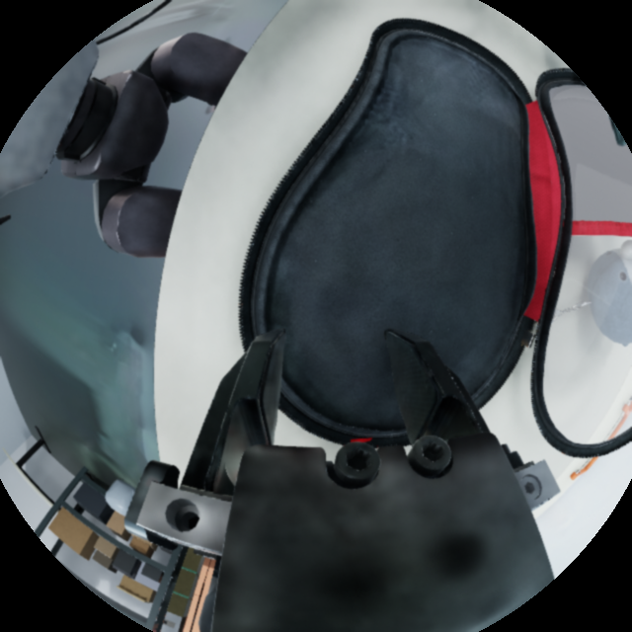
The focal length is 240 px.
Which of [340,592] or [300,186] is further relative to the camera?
[300,186]

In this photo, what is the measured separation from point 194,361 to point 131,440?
185.8 cm

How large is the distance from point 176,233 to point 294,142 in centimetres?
8.2

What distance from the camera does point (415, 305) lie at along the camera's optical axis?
0.411 feet

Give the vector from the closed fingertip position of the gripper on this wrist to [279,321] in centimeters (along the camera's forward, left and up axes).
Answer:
(2.2, 2.8, 0.5)

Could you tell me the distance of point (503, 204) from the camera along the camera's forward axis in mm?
105

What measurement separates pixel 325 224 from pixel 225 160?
66mm

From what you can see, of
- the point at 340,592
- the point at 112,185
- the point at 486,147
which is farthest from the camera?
the point at 112,185

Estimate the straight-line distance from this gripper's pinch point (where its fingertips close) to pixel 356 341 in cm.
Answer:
2.9

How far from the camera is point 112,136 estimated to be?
135 mm

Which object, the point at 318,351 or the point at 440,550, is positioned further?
the point at 318,351

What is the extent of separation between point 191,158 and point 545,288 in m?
1.08

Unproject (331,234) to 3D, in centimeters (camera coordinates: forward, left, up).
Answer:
(11.6, -0.8, 4.0)

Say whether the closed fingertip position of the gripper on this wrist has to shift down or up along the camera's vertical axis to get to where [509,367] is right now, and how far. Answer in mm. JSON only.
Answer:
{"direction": "down", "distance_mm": 28}

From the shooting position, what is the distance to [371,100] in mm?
91

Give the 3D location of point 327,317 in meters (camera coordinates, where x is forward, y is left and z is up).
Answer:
(0.129, -0.006, -0.001)

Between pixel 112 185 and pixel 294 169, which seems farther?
pixel 112 185

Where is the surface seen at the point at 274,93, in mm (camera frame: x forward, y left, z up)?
(93, 23, 122)

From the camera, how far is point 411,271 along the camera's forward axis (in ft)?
0.39

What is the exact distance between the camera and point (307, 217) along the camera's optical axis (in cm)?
11.3

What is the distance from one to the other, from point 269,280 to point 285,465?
0.349 ft

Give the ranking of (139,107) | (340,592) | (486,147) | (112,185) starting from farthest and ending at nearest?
(112,185) → (139,107) → (486,147) → (340,592)

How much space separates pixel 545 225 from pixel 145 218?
368 mm

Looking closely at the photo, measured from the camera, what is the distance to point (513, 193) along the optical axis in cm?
10.1

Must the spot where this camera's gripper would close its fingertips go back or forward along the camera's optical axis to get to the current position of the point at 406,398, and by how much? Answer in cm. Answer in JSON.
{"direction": "back", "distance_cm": 3.0}

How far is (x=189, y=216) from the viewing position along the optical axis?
0.379ft

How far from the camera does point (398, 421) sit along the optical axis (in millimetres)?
149
